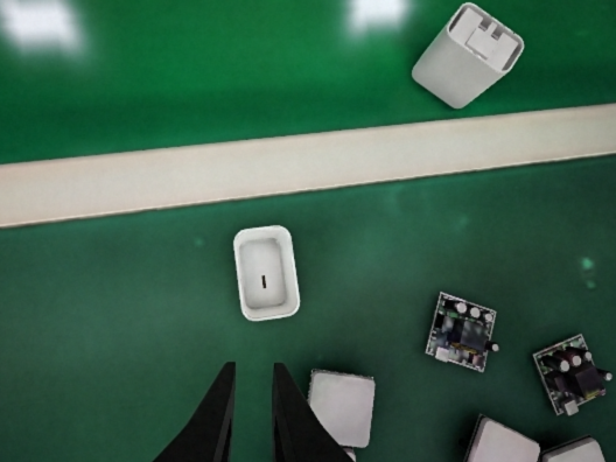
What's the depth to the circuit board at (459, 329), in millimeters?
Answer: 191mm.
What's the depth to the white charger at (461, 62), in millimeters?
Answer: 193mm.
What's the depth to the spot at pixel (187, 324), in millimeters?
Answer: 190mm.
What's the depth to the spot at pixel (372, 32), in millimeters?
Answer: 229mm.
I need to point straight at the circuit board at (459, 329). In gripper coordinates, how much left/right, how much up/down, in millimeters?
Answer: Right: 120mm / down: 43mm.
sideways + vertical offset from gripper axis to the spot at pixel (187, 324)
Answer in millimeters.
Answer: Left: 43mm / down: 40mm.
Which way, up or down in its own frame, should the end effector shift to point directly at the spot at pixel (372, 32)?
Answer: Up.
